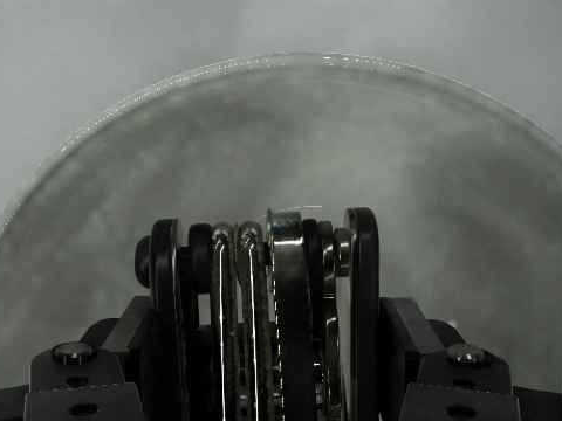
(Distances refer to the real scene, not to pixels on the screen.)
the spot at pixel column 19, row 89 to the spot at pixel column 379, row 207 dist:
4.5 inches
the spot at pixel column 288, row 291/the spot at pixel column 502, row 400 farther from lens:
The spot at pixel column 288, row 291
depth of the spot at pixel column 379, row 207:
9.0 inches
extra depth of the spot at pixel column 19, row 89 over the spot at pixel column 299, row 308:
3.7 inches
the spot at pixel column 63, row 276 camera distance:
7.9 inches
the spot at pixel column 255, row 402 observed depth:
5.5 inches
